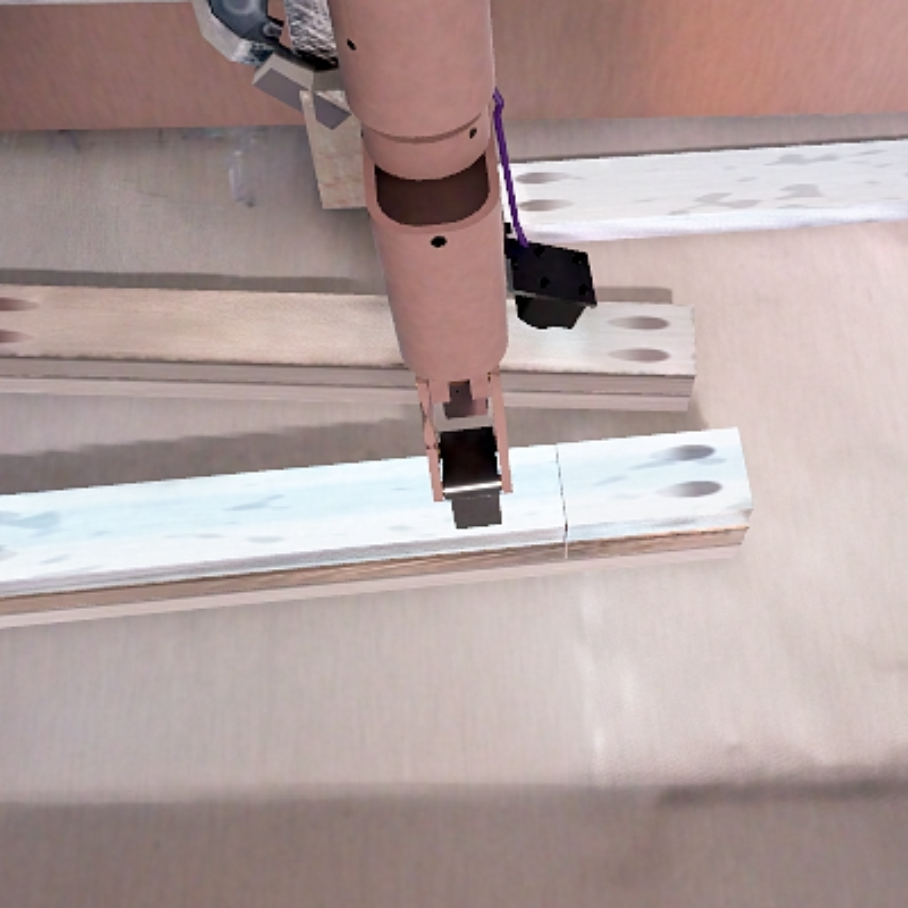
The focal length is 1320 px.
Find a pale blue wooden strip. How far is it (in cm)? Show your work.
Location: (119, 545)
Edge pixels: (233, 474), (242, 571)
Apparent size = √((242 - 233)² + (571 - 474)²) = 97 px
True size ≈ 4.6 cm
Distance = focal length · true size / apparent size = 1320 · 4.6 / 97 = 62.6 cm
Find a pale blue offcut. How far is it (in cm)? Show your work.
Location: (611, 489)
Edge pixels: (561, 493), (746, 475)
Apparent size = √((746 - 561)² + (493 - 475)²) = 186 px
True size ≈ 8.9 cm
Distance = focal length · true size / apparent size = 1320 · 8.9 / 186 = 63.2 cm
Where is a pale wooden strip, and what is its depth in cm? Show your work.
Location: (718, 198)
Edge pixels: (760, 150), (765, 229)
Apparent size = √((765 - 760)² + (229 - 150)²) = 79 px
True size ≈ 4.6 cm
Distance = focal length · true size / apparent size = 1320 · 4.6 / 79 = 76.9 cm
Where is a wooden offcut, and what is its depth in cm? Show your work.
Location: (716, 534)
Edge pixels: (565, 550), (746, 532)
Apparent size = √((746 - 565)² + (550 - 532)²) = 182 px
True size ≈ 8.9 cm
Distance = focal length · true size / apparent size = 1320 · 8.9 / 182 = 64.5 cm
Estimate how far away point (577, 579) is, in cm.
67.1
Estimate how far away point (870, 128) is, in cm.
79.9
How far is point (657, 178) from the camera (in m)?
0.754
